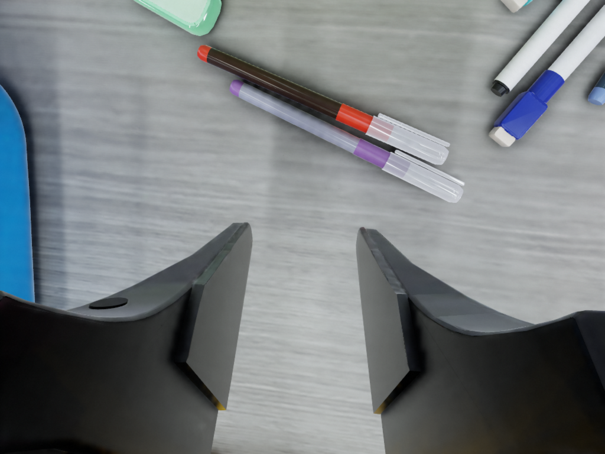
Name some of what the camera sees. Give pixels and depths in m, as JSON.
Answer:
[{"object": "dark brown pen", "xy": [293, 91], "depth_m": 0.216}, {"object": "pale purple pen", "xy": [341, 138], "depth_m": 0.218}]

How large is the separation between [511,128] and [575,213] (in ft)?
0.206

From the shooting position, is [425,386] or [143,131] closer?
[425,386]

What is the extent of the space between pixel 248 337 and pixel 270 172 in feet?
0.344

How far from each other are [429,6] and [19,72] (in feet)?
0.777

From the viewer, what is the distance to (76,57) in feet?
0.773

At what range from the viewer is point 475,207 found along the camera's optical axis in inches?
8.93

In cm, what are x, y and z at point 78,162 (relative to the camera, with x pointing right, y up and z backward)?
(-13.6, 3.9, -24.8)

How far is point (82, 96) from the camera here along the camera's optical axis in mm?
240

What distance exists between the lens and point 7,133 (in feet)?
0.730

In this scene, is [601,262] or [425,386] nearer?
[425,386]

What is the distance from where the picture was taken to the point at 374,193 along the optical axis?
0.231 meters

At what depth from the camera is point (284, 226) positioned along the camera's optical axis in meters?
0.241

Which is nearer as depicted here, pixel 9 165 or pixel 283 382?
pixel 9 165

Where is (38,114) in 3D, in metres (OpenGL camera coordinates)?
(-0.159, 0.068, -0.245)

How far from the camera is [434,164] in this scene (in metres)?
0.225

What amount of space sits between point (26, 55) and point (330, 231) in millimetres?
207

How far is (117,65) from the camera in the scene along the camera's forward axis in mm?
234
